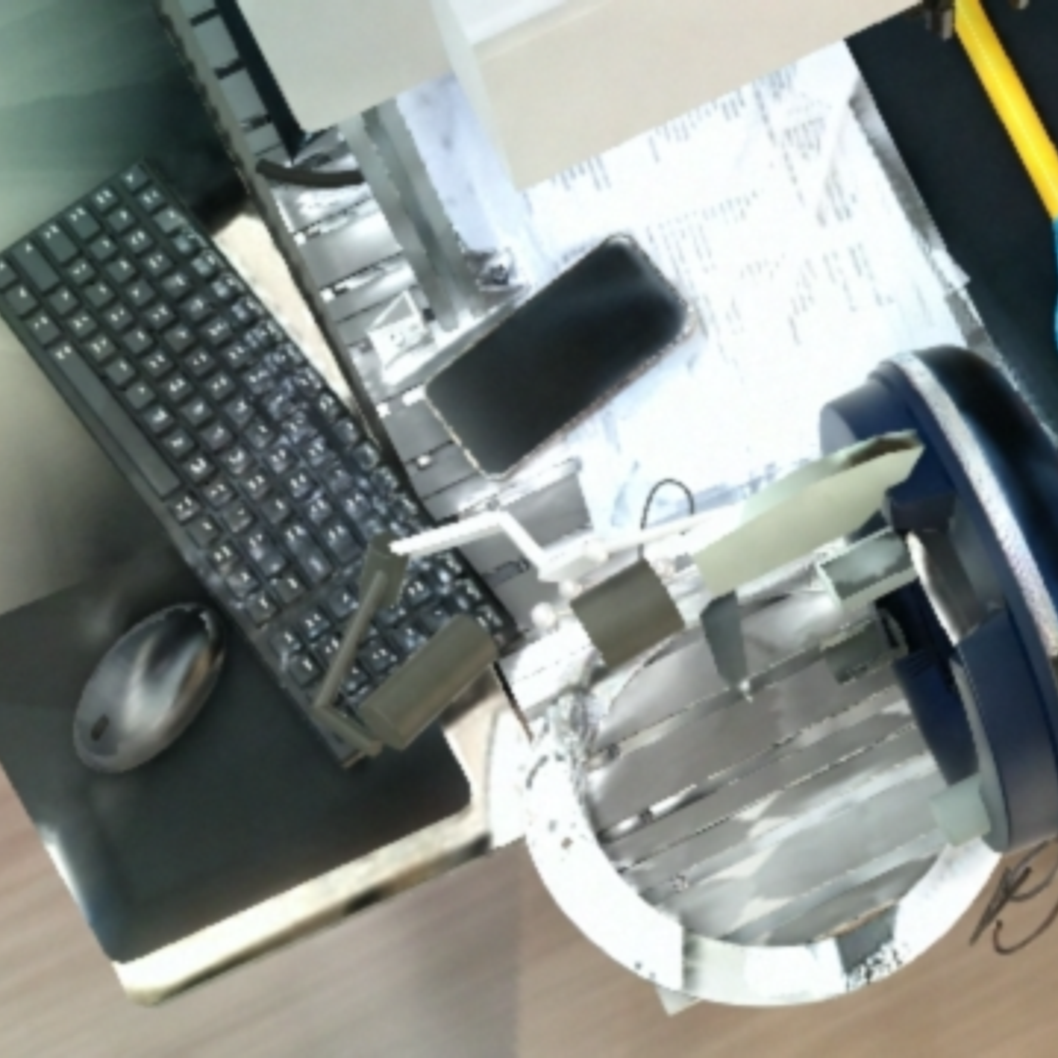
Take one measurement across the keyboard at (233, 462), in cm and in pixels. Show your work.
Real span ~ 12.5 cm
Endpoints: (155, 522), (331, 389)
Span in pixels = sqrt((331 - 155)**2 + (522 - 389)**2) = 221 px
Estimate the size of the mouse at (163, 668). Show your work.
Real span ~ 10.8 cm
Endpoints: (87, 764), (211, 609)
Span in pixels = sqrt((211 - 87)**2 + (764 - 609)**2) = 198 px
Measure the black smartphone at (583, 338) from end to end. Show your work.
Real span ~ 15.2 cm
Endpoints: (453, 440), (664, 276)
Span in pixels = sqrt((664 - 453)**2 + (440 - 276)**2) = 267 px
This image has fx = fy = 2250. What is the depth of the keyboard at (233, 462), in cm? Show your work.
Depth = focal length * real span / span in pixels = 2250 * 12.5 / 221 = 127.3 cm
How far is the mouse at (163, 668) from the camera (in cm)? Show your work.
Depth = focal length * real span / span in pixels = 2250 * 10.8 / 198 = 122.7 cm
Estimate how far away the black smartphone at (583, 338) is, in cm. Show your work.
Depth = focal length * real span / span in pixels = 2250 * 15.2 / 267 = 128.1 cm
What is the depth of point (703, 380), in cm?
127.8
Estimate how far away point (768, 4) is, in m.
0.19
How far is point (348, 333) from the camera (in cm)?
130.7
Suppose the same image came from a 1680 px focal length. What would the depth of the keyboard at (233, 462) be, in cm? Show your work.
Depth = focal length * real span / span in pixels = 1680 * 12.5 / 221 = 95.0 cm
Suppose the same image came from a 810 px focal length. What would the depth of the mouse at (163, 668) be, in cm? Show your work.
Depth = focal length * real span / span in pixels = 810 * 10.8 / 198 = 44.2 cm
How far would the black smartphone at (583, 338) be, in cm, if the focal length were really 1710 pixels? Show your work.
Depth = focal length * real span / span in pixels = 1710 * 15.2 / 267 = 97.3 cm
